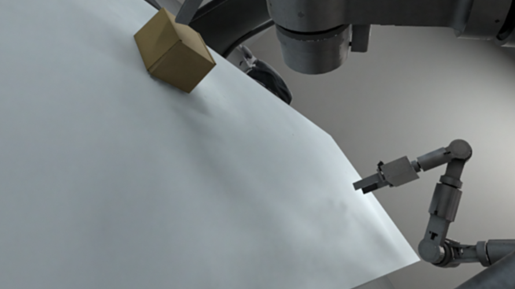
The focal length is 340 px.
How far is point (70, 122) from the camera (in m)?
0.361
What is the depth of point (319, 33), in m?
0.277
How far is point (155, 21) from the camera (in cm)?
62.9
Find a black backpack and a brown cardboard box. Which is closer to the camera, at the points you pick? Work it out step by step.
Black backpack: pixel (264, 74), depth ≈ 207.3 cm
Brown cardboard box: pixel (182, 45), depth ≈ 58.7 cm
Comparison: 58.7 < 207.3
Closer to the camera: brown cardboard box
